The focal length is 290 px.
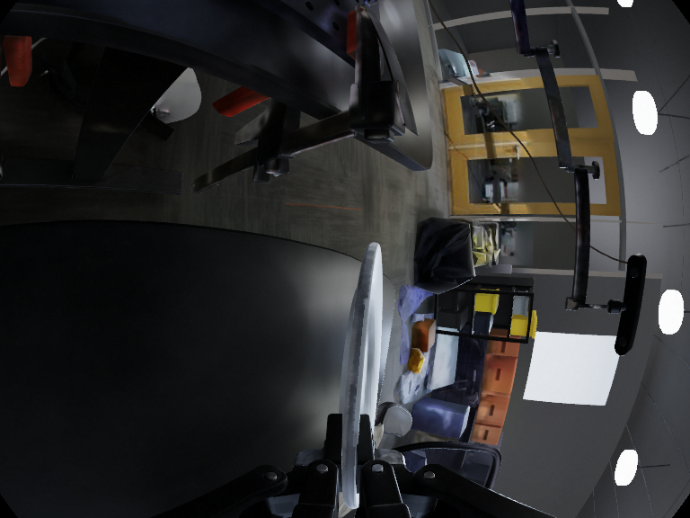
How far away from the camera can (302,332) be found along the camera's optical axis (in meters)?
0.262

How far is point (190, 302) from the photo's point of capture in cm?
17.0

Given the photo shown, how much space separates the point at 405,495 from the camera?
0.077 metres

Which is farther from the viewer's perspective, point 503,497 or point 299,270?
point 299,270

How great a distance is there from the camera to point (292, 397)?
251 mm

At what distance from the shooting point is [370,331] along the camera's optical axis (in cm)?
26.3

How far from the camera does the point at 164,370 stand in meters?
0.152

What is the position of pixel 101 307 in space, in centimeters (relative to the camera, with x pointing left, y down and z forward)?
(13.7, 2.7, 12.0)

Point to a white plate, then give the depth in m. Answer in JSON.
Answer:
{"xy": [366, 382], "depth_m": 0.257}

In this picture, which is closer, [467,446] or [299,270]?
[299,270]

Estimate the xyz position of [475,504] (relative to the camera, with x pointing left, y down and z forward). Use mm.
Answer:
(-42, 79, 62)

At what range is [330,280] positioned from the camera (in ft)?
0.968

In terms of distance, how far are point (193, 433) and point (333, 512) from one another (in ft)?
0.516

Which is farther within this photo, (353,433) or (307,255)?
(307,255)

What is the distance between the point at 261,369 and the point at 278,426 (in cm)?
6.8

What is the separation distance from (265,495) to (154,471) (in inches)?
5.55

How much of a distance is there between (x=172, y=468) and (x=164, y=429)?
0.118 ft

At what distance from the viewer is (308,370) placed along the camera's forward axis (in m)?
0.270
